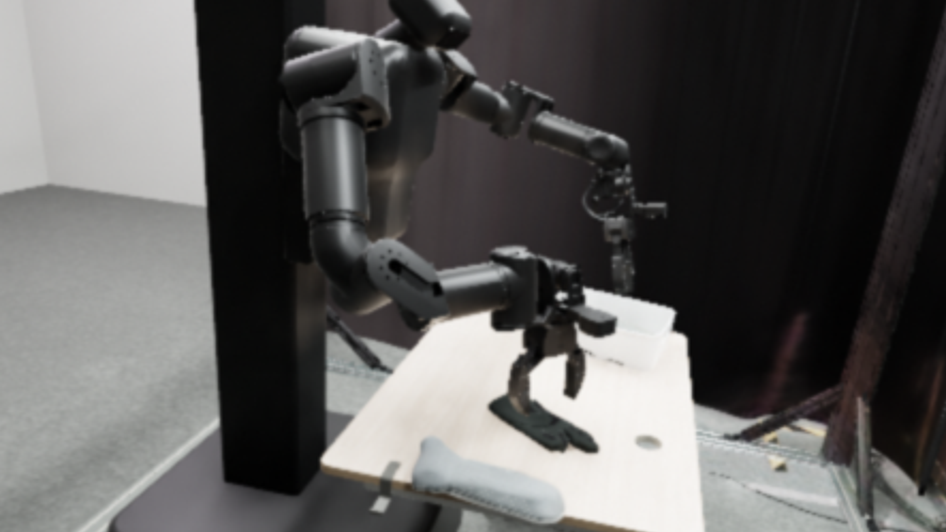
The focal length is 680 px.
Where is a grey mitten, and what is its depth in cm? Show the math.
Pixel: (505, 486)
Edges: (416, 461), (565, 502)
Apparent span = sqrt((565 - 416)^2 + (502 - 461)^2) = 155 px
True span ≈ 23.0 cm
Depth = focal length * true span / apparent span = 680 * 23.0 / 155 = 100.9 cm
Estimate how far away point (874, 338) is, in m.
2.156
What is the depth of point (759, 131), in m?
2.413
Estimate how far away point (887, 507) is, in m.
2.145
